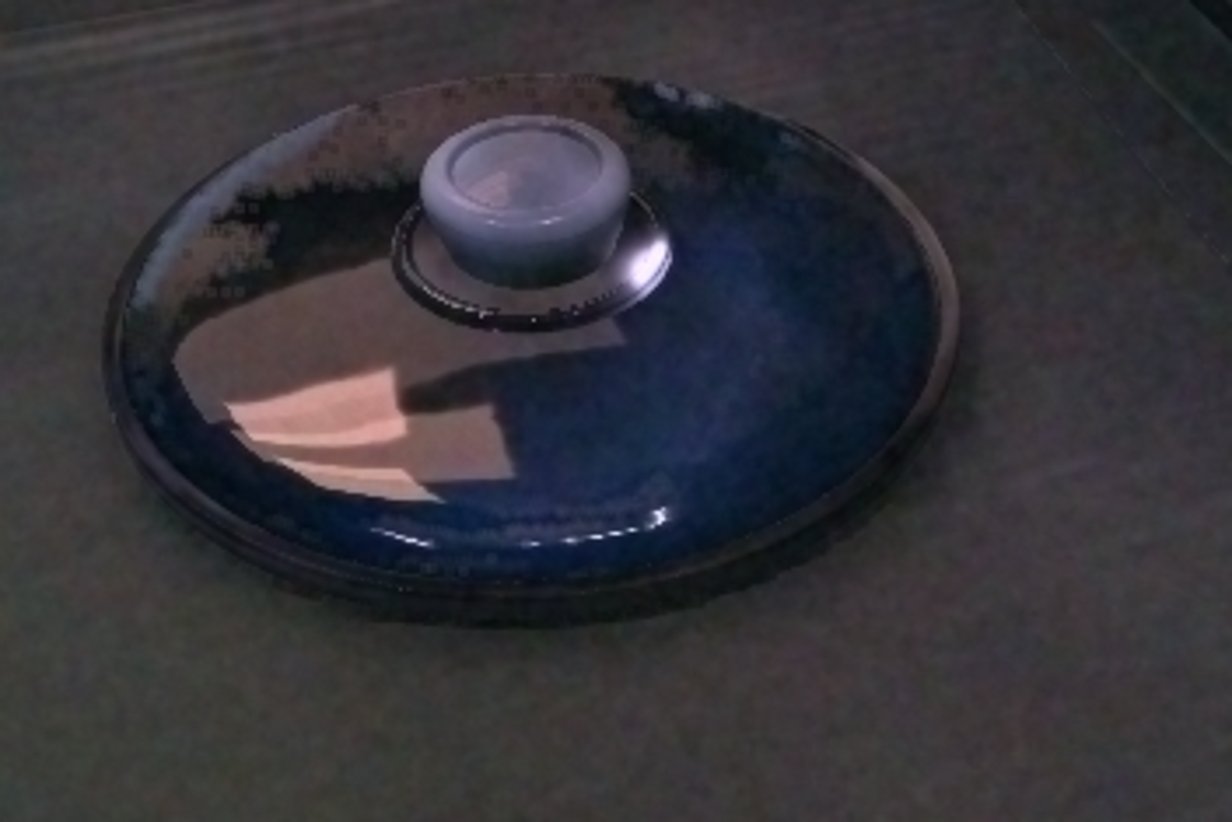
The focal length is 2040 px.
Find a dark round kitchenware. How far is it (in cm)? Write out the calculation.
Pixel: (586, 348)
Edges: (101, 346), (959, 346)
Size in the image = 959 - 101 = 858 px
True size ≈ 11.5 cm
Distance = focal length × true size / size in the image = 2040 × 11.5 / 858 = 27.3 cm
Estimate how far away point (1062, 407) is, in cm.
28.1
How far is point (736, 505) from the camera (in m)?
0.251
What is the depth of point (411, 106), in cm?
30.5
